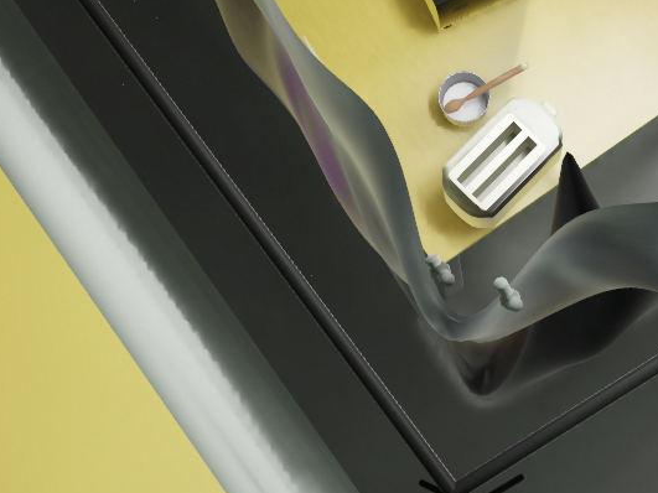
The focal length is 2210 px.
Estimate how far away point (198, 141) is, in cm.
309.2
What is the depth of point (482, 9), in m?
4.350
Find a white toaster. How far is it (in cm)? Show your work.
Pixel: (482, 176)
Edge pixels: (453, 211), (556, 108)
Size in pixels = sqrt((556 - 453)^2 + (211 - 108)^2) = 146 px
True size ≈ 27.8 cm
Depth = focal length * true size / size in pixels = 2210 * 27.8 / 146 = 420.8 cm
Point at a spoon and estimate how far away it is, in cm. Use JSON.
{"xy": [455, 107], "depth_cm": 434.5}
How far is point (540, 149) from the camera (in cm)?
419.1
